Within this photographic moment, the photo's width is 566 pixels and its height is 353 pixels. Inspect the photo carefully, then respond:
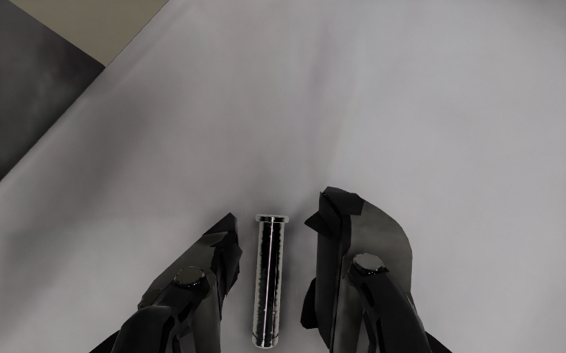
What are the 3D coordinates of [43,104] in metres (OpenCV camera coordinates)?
(-0.116, -0.035, 0.134)

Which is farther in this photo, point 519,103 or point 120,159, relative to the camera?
point 519,103

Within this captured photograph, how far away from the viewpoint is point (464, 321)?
14.1cm

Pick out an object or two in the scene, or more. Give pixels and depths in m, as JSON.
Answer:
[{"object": "silver metal pin", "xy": [270, 240], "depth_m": 0.127}]

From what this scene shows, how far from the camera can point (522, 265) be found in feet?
0.484

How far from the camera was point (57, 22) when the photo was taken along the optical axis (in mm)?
922

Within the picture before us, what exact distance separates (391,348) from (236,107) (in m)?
0.129

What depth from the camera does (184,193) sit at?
0.461ft

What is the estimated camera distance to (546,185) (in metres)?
0.155

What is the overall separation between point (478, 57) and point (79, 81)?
8.80 inches

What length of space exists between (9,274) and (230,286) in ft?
0.364

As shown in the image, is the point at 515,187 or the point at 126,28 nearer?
the point at 515,187

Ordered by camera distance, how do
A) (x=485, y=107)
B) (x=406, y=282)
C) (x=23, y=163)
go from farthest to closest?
(x=485, y=107) → (x=23, y=163) → (x=406, y=282)

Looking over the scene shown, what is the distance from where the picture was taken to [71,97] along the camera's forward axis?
144mm

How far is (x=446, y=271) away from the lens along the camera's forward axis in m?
0.144

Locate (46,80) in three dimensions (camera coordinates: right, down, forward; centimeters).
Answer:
(-11.1, -4.5, 12.9)

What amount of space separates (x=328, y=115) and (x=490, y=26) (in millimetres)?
117

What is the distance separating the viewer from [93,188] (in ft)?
0.452
